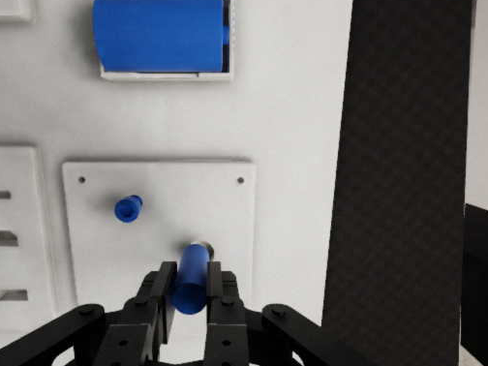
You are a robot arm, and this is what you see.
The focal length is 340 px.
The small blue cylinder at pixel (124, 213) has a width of 1.3 cm.
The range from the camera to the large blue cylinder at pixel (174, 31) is 15.0 cm.
